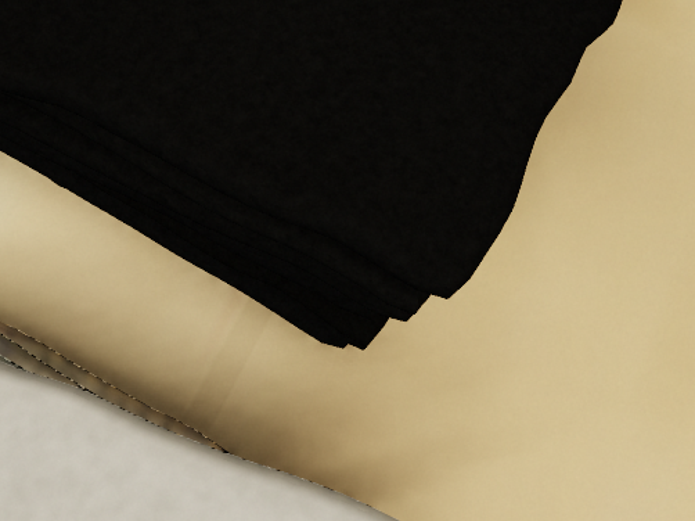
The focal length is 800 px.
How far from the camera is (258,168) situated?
0.629ft

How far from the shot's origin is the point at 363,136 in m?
0.194

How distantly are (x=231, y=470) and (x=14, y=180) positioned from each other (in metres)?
0.147

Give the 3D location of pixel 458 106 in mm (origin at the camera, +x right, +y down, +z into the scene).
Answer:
(28, -39, 197)

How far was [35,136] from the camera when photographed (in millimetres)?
227

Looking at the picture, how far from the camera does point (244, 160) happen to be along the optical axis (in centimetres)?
19.3

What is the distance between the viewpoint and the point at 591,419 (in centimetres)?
29.1

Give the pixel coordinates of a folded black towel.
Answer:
(404, 24)

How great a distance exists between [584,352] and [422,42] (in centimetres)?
14.4

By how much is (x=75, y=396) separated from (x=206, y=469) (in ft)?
0.121

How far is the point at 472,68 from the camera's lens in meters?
0.201

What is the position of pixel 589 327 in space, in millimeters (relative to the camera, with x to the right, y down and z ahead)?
(88, 24, 297)

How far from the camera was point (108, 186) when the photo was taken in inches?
9.33

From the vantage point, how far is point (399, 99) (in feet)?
0.648

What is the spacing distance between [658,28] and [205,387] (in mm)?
231
